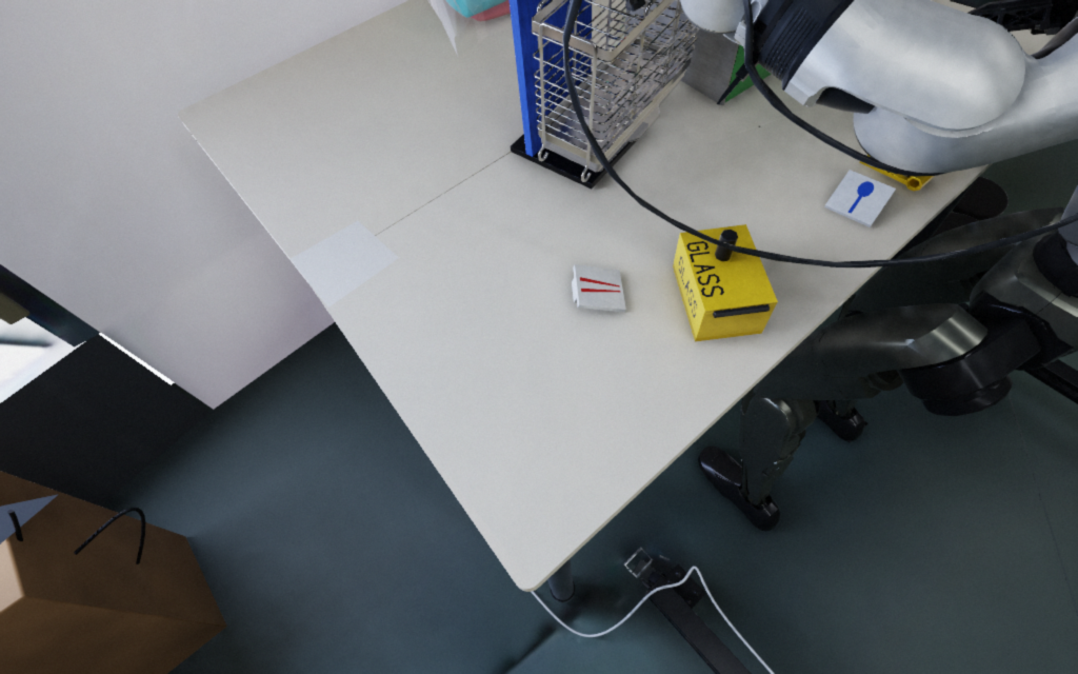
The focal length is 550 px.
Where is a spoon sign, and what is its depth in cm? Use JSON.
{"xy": [845, 201], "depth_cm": 59.2}
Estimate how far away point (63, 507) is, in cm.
91.6
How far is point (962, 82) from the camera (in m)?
0.281
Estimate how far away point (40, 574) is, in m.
0.770
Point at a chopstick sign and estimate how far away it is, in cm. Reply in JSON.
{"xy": [593, 294], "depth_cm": 54.4}
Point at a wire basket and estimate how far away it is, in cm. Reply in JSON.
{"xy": [630, 111], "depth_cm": 55.0}
